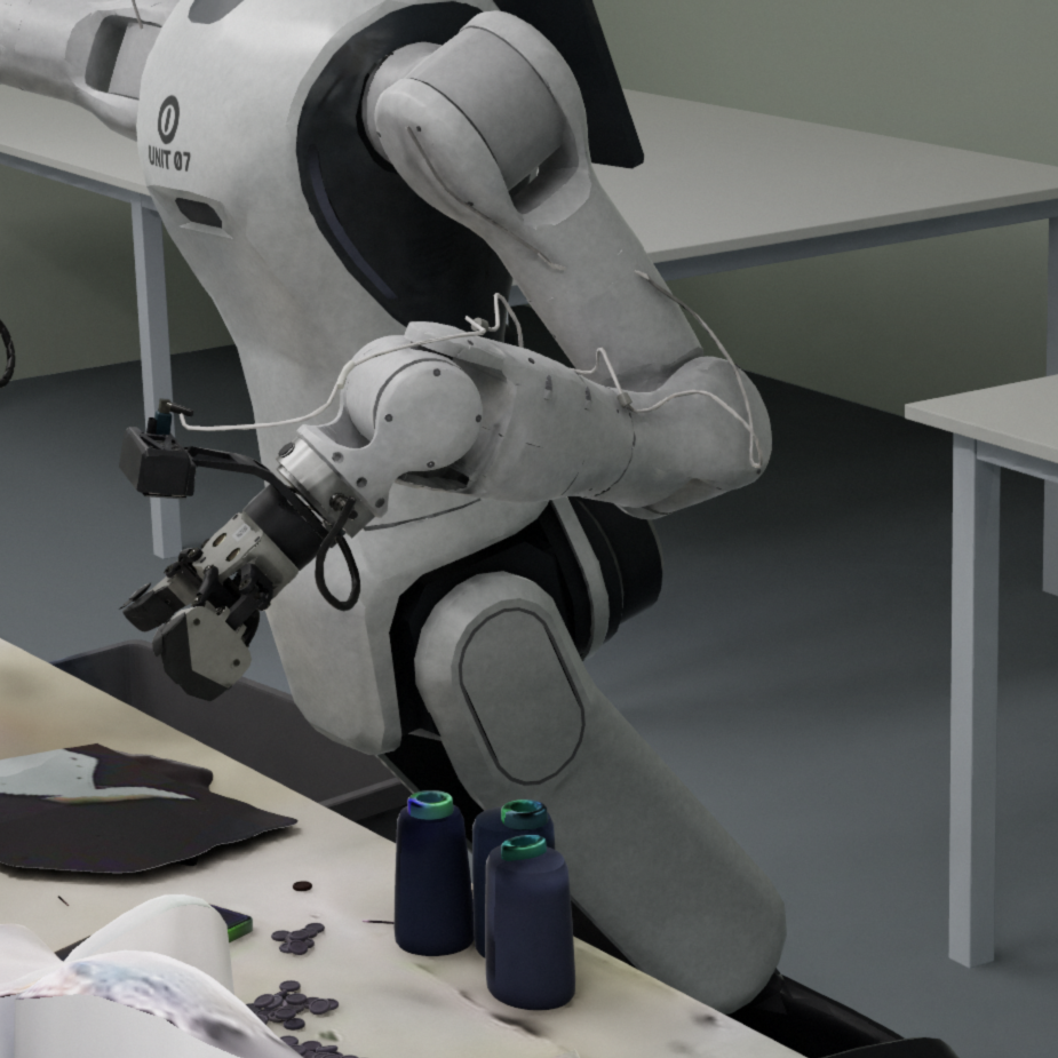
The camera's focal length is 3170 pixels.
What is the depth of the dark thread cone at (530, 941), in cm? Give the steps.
Real span ≈ 11.7 cm
Edge pixels: (530, 834), (530, 1009)
Span in pixels = 1009 − 834 = 175 px
Depth = focal length × real span ÷ span in pixels = 3170 × 11.7 ÷ 175 = 211.9 cm
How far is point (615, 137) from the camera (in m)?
2.51
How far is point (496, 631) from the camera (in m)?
2.54
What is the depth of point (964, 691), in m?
3.78
